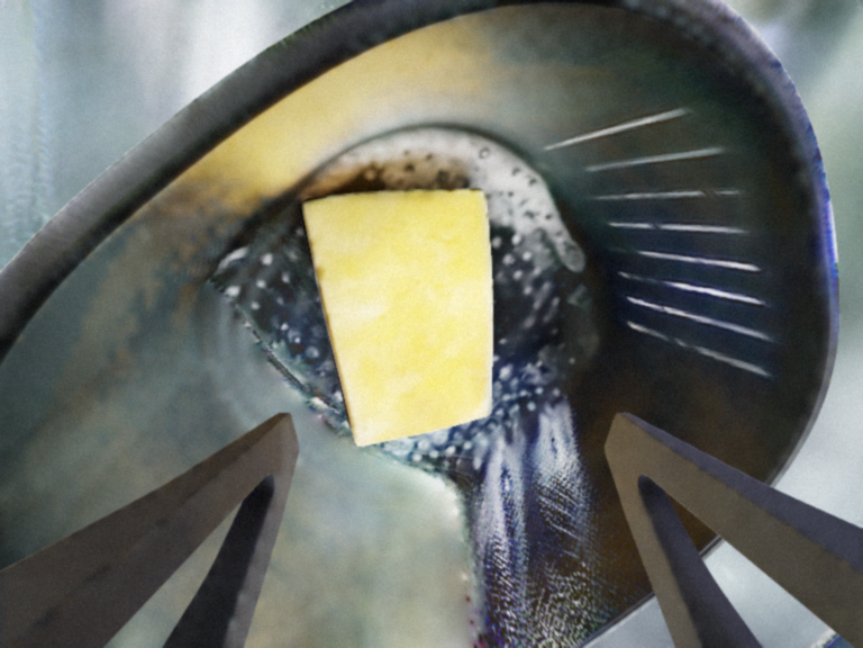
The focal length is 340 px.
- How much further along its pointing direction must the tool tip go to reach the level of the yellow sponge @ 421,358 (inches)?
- approximately 2.5 in
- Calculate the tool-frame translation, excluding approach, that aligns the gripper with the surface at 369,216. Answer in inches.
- left by 1.2 in and up by 1.7 in
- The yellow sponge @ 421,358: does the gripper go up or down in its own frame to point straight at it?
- down
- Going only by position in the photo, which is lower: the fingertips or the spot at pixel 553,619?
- the spot at pixel 553,619
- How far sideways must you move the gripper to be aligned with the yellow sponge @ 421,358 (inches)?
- left by 0.4 in
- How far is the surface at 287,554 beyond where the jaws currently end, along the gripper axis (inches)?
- approximately 0.6 in
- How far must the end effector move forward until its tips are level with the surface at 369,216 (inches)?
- approximately 2.8 in
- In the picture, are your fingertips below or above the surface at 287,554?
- above
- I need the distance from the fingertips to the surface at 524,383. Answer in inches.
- approximately 5.3 in
